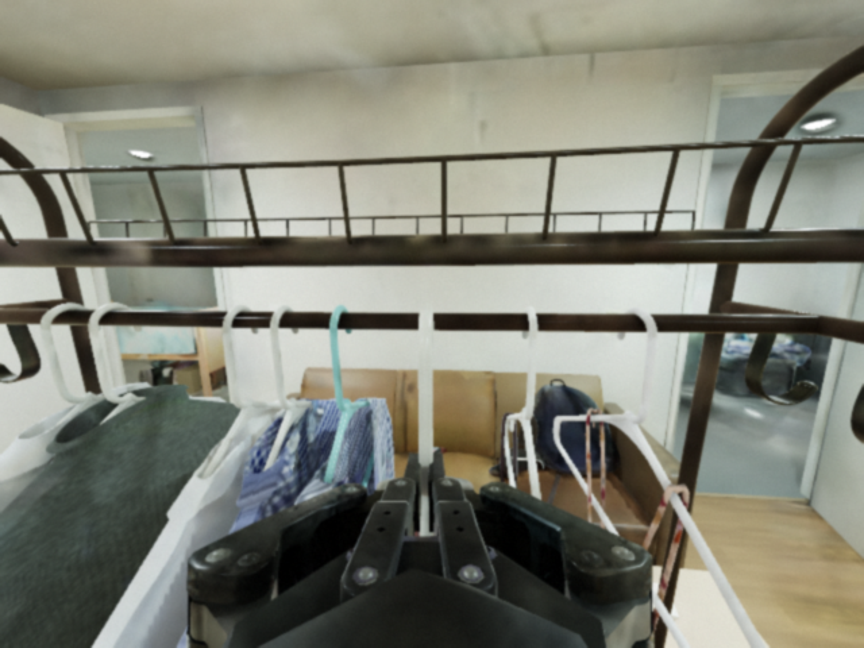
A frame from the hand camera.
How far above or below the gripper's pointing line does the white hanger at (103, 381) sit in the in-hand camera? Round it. Up: 0.03 m
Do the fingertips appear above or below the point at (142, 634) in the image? Above
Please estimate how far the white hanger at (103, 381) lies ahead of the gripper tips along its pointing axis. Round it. 0.14 m
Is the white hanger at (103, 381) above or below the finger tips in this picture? Above
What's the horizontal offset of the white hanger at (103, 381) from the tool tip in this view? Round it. Left: 0.32 m
